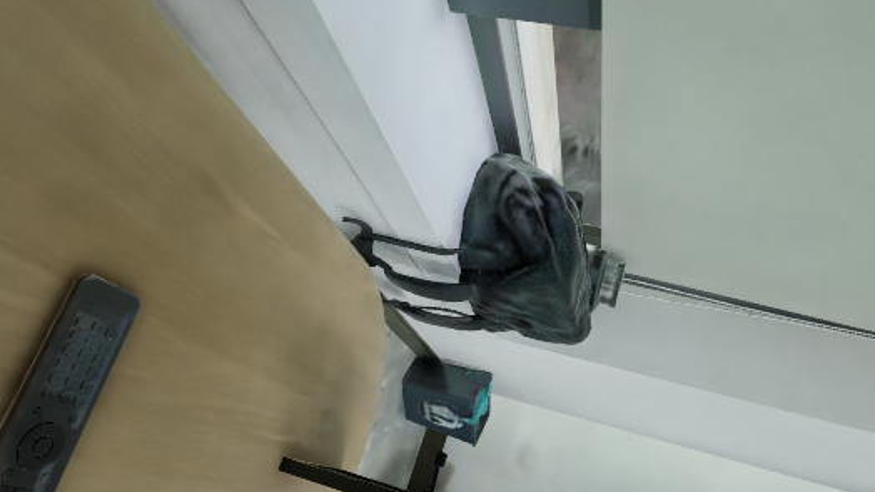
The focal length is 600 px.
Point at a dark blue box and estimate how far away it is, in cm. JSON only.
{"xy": [446, 394], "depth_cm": 209.7}
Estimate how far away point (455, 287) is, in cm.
117.2
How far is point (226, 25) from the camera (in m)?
0.68
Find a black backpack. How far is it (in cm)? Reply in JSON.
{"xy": [536, 264], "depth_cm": 101.5}
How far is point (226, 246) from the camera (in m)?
0.46
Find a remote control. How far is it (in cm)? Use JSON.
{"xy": [62, 391], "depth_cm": 34.5}
